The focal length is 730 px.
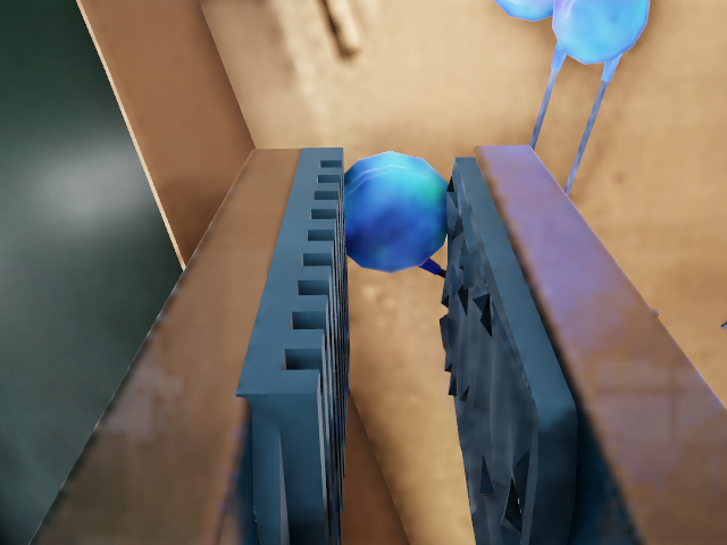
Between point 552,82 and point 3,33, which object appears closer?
point 552,82

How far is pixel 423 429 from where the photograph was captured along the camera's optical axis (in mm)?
120

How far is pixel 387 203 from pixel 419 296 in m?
0.043

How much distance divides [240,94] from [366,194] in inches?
1.90

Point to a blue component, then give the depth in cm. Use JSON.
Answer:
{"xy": [401, 226], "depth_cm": 7.3}

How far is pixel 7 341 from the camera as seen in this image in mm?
141

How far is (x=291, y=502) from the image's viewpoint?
3.9 cm

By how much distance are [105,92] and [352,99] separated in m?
0.043

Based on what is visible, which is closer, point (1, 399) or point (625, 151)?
point (625, 151)

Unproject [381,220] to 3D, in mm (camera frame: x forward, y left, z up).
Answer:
(73, -2, 5)

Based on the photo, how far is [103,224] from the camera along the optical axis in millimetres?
128

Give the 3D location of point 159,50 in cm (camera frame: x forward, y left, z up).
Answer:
(9.9, 2.7, 3.0)

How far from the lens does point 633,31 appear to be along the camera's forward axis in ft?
0.300

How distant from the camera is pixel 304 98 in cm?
10.9

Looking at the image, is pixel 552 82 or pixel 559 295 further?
pixel 552 82

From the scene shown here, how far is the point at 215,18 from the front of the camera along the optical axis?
4.30 inches

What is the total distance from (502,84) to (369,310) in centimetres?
4.0

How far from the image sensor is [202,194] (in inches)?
3.93
